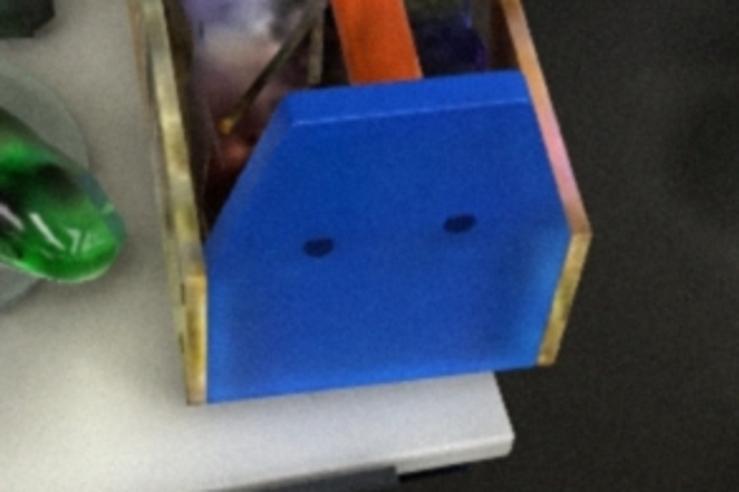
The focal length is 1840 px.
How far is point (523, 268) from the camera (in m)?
0.53
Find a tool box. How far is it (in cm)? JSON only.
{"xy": [430, 167], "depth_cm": 47.9}
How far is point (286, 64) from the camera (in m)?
0.57
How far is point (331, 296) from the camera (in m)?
0.52
